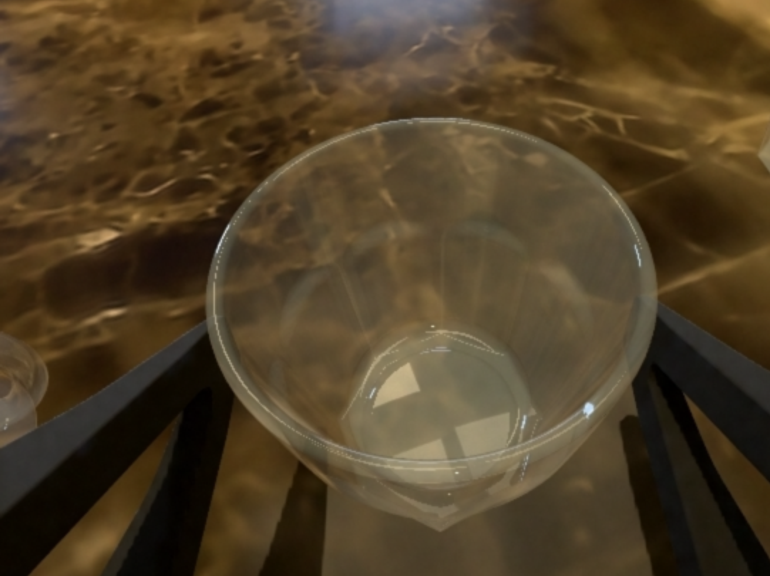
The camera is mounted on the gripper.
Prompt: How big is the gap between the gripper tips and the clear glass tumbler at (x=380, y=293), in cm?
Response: About 3.5 centimeters.

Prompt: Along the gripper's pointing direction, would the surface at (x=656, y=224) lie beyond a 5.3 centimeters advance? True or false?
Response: True.

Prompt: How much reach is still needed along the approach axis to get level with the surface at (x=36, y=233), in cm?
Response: About 9.0 centimeters.

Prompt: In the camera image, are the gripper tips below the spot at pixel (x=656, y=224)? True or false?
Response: True.

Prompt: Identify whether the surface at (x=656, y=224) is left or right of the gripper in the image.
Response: Right.

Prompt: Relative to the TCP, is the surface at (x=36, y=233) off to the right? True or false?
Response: False.

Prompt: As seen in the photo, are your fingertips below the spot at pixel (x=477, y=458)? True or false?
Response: False.

